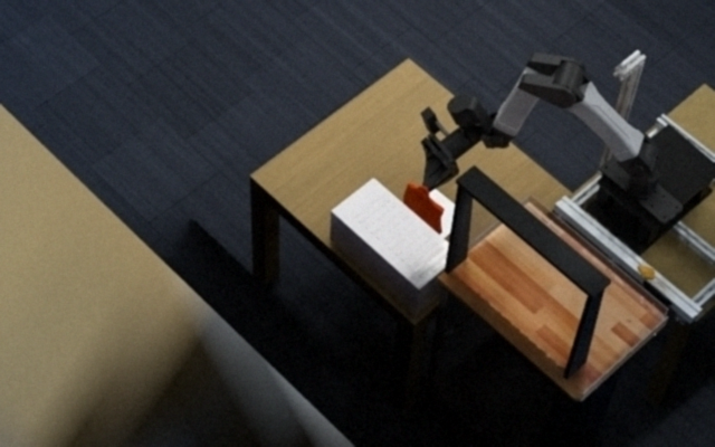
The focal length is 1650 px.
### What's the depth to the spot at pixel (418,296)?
about 3.65 meters

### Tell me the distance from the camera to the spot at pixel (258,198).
about 3.96 meters

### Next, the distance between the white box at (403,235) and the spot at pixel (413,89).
about 0.52 meters

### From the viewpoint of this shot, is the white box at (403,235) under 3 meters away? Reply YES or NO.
NO

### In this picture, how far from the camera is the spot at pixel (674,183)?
about 3.76 meters

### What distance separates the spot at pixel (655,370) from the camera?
about 4.02 meters

